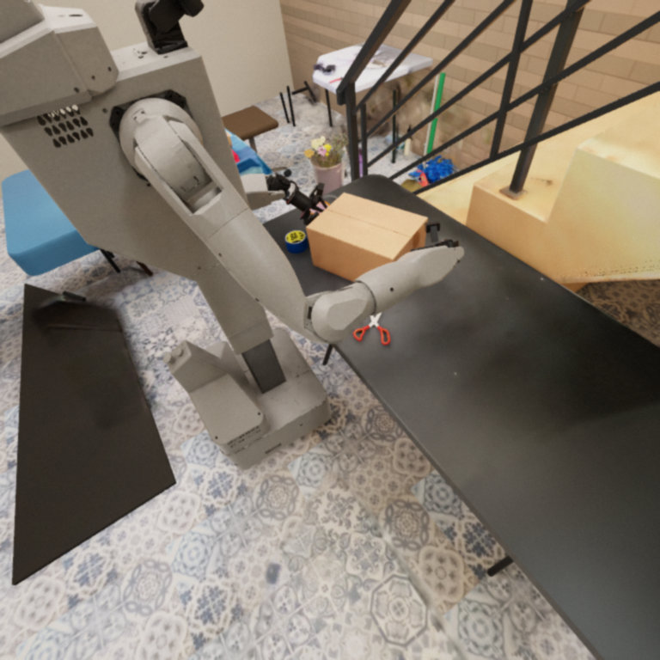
quick check: the blue tape roll @ <298, 248> or the surface at <639, 276> closer to cam?
That would be the surface at <639, 276>.

Find the distance between the surface at <640, 206> and the camera. No need to be exact.
Roughly 0.9 m.

How far off is the surface at <121, 51> from whoever took this picture? No need to be exact.
Maybe 0.8 m.

Estimate the camera's range to the surface at <296, 524>. No need to be exact.
Maybe 1.5 m.

Less than 5 m between the lens and the surface at <323, 193>?
Yes

Find the depth of the surface at <256, 468>. No need to be exact.
Its depth is about 1.7 m.

Could you estimate how far the surface at <159, 599> is from the camera? No need to be exact.
About 1.4 m.

Please estimate how far the blue tape roll @ <298, 248> lies from the surface at <640, 206>. No need to be exact.
Best guess: 1.0 m.

